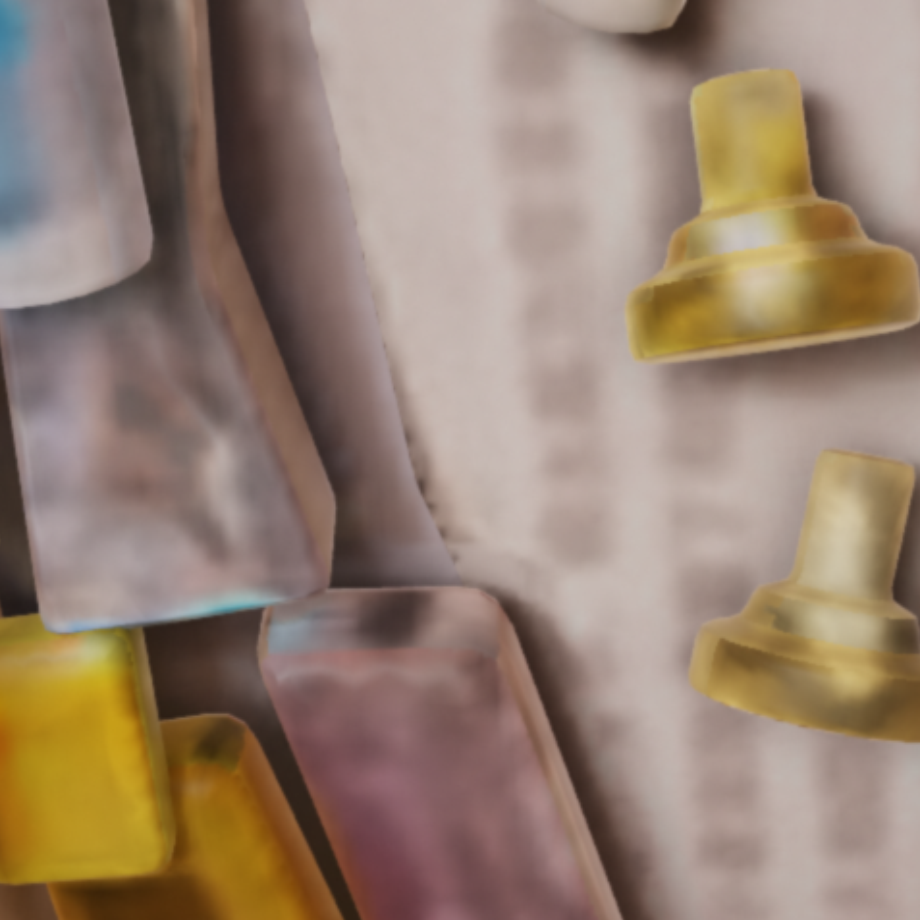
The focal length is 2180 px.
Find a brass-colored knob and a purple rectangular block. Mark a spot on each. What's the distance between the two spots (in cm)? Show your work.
Brass-colored knob: pixel (789, 654), depth ≈ 14.2 cm
Purple rectangular block: pixel (458, 697), depth ≈ 14.9 cm
Offset across the image ≈ 2.1 cm
Depth offset = 14.9 - 14.2 = 0.7 cm
Straight-line distance = √(offset across the image² + depth offset²) = √(2.1² + 0.7²) = 2.2 cm
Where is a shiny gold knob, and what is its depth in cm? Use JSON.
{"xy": [828, 280], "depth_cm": 12.8}
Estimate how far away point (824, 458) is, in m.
0.147
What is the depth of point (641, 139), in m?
0.144
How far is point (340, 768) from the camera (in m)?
0.153
